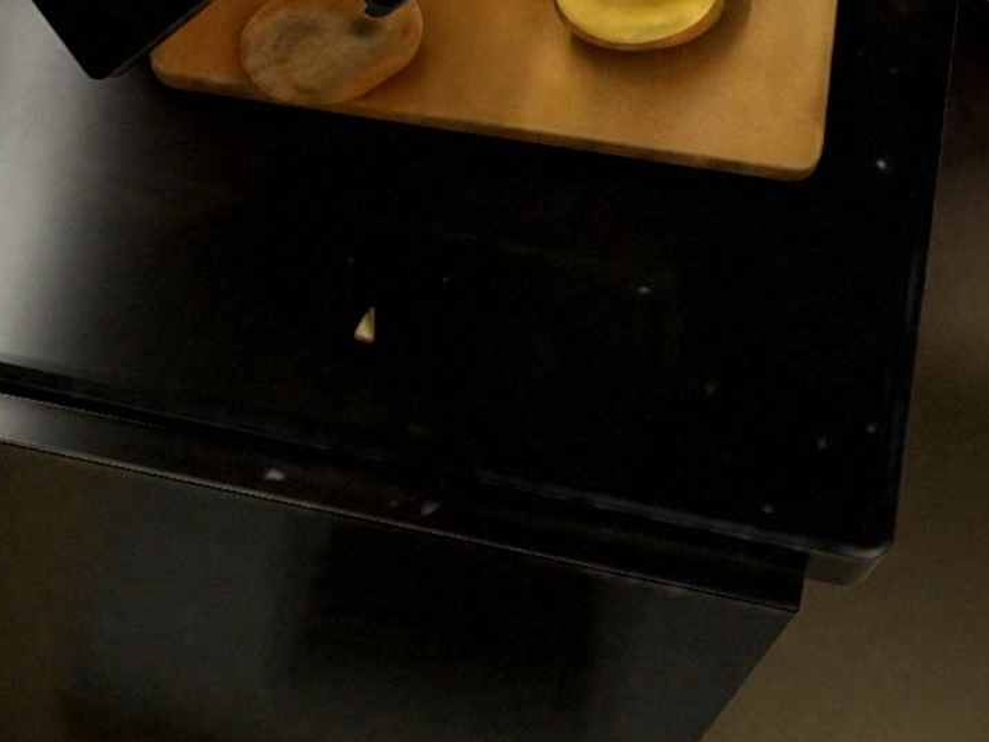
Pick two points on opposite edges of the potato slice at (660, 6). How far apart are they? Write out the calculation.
Actual span: about 5.7 cm
Endpoints: (555, 12), (718, 4)
Span in pixels = sqrt((718 - 555)^2 + (12 - 4)^2) = 163 px
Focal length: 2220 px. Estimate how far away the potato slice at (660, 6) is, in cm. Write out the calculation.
Distance from the camera = focal length * actual span / span in pixels = 2220 * 5.7 / 163 = 77.6 cm
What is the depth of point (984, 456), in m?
1.596
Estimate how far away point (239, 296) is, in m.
0.770
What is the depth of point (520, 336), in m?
0.759
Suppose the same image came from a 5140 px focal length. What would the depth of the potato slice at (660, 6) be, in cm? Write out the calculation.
Distance from the camera = focal length * actual span / span in pixels = 5140 * 5.7 / 163 = 179.7 cm
